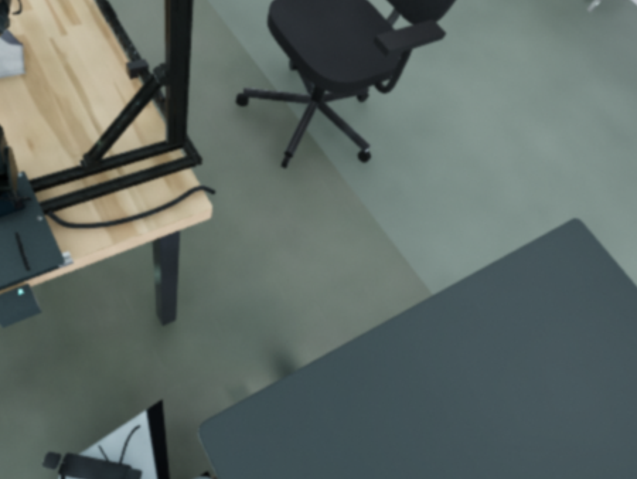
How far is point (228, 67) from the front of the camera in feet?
7.448

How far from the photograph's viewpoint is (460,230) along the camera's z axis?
2.161m

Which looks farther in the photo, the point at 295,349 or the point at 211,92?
the point at 211,92

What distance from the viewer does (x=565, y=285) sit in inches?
47.43

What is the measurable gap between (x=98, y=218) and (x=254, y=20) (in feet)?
6.084

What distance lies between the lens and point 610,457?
101.6 centimetres

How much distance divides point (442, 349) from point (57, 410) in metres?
1.129

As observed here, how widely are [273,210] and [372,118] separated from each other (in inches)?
29.44

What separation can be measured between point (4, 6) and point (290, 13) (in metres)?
1.097

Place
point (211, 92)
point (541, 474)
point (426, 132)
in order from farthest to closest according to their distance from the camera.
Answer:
point (426, 132) → point (211, 92) → point (541, 474)

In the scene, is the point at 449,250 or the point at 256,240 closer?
the point at 256,240

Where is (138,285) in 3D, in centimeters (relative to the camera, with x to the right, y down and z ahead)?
(-61.5, 15.7, 167.0)

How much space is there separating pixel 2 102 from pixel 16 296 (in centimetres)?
44.8

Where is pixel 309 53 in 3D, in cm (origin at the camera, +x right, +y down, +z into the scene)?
(-3.3, -65.6, 173.8)

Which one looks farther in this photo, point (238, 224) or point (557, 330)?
point (238, 224)

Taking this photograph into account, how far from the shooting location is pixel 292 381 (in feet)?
3.014

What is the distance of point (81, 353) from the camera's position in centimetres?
152.0

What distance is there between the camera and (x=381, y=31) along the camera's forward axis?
74.94 inches

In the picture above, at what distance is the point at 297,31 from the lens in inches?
69.99

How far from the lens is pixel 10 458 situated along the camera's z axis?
1344mm

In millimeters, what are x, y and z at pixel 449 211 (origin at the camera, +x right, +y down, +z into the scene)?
(578, -122, 2196)

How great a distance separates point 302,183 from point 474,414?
1279 millimetres

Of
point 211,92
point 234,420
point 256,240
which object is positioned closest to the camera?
point 234,420
